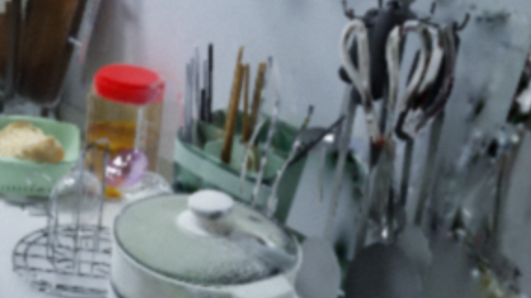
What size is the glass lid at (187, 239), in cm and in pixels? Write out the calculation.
True span ≈ 16.2 cm
Opposite edges: (115, 239), (296, 239)
Span in pixels = 296 - 115 = 181 px
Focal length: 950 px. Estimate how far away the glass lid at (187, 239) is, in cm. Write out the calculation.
Distance from the camera = focal length * true span / span in pixels = 950 * 16.2 / 181 = 85.0 cm
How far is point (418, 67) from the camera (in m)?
0.843
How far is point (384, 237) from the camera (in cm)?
95.2
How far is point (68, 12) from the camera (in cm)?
121.9
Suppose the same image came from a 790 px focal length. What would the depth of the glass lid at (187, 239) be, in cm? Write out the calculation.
Distance from the camera = focal length * true span / span in pixels = 790 * 16.2 / 181 = 70.7 cm
